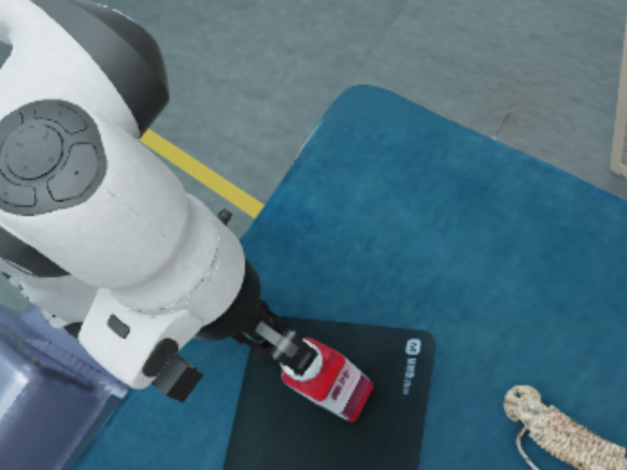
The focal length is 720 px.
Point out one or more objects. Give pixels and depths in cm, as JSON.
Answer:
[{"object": "red drink bottle", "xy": [325, 388], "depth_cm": 74.6}]

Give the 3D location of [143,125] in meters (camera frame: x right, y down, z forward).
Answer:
(-0.117, -0.076, 0.507)

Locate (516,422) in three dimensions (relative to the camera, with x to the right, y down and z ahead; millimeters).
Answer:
(234, 216, 812)

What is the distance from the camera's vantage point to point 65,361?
1152mm

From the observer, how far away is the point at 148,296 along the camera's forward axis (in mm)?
464

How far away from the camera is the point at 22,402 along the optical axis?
102.6cm

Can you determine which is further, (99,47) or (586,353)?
(586,353)

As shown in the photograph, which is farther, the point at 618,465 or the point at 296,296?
the point at 296,296

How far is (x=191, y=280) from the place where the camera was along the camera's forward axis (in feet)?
1.54

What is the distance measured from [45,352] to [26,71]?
0.77 metres

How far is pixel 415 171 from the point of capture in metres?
0.99

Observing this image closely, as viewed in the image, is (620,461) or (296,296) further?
(296,296)

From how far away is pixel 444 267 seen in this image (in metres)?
0.92

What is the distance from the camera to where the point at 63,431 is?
1.12 m

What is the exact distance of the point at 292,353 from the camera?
567mm

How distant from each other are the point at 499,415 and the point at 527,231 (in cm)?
23.5

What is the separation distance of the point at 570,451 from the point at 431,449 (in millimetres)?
161

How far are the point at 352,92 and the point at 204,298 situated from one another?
0.65m
